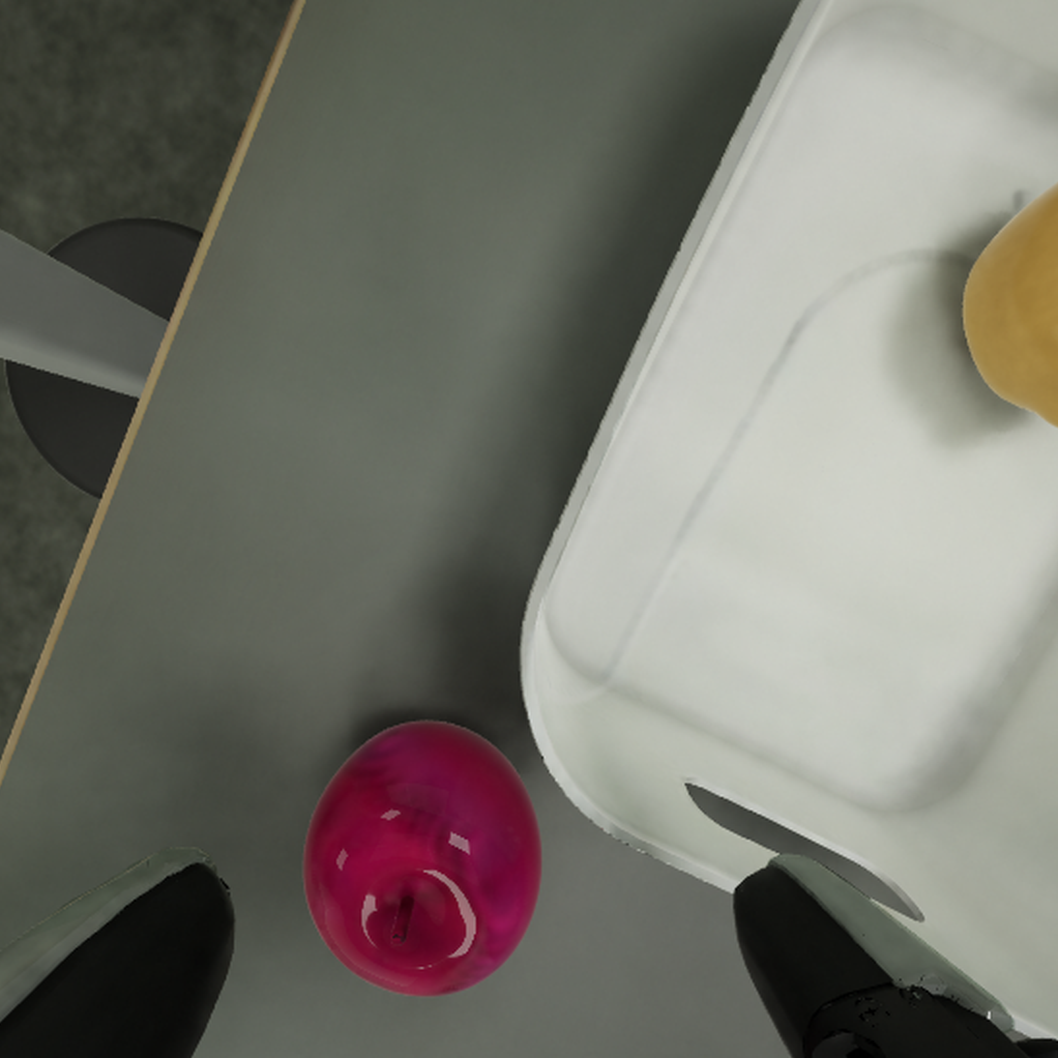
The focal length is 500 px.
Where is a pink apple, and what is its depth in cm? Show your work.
Position in the image: (438, 809)
Endpoints: (304, 857), (541, 857)
Span in the image = 541 - 304 = 237 px
Actual span ≈ 7.2 cm
Distance = focal length × actual span / span in the image = 500 × 7.2 / 237 = 15.2 cm
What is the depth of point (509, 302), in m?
0.192
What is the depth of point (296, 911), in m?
0.218
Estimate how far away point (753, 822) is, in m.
0.207
